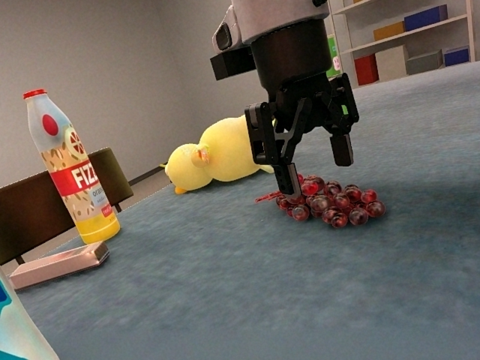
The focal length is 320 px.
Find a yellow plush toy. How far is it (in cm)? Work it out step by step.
Location: (226, 154)
Opposite edges: (207, 128), (219, 180)
Size in pixels = √((219 − 207)² + (180 − 128)²) = 53 px
True size ≈ 9.5 cm
Distance = focal length × true size / size in pixels = 320 × 9.5 / 53 = 57.4 cm
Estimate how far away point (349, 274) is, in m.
0.255
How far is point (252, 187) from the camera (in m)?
0.522
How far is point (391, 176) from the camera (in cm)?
40.2
